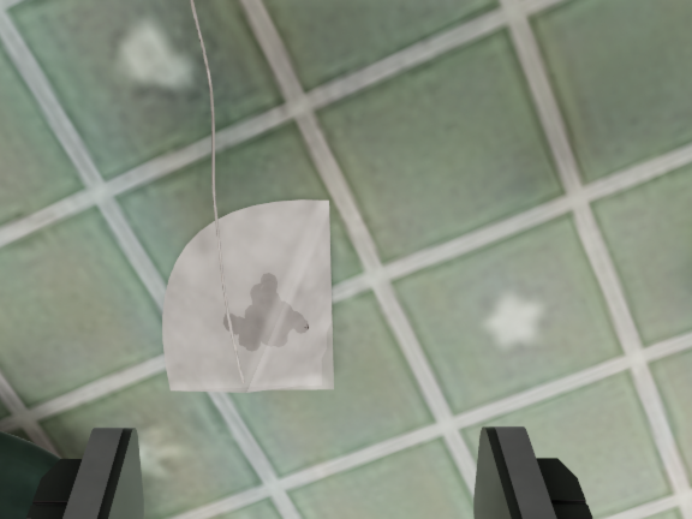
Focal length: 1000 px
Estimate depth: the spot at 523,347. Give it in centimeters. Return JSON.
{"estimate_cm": 25.0}
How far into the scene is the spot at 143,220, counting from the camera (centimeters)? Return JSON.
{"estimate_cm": 23.0}
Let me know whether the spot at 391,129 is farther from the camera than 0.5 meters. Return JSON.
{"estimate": false}
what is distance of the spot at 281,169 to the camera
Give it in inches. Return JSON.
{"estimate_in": 8.9}
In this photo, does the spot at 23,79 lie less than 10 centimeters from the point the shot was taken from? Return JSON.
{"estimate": false}
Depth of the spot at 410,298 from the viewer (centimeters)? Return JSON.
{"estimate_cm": 24.2}
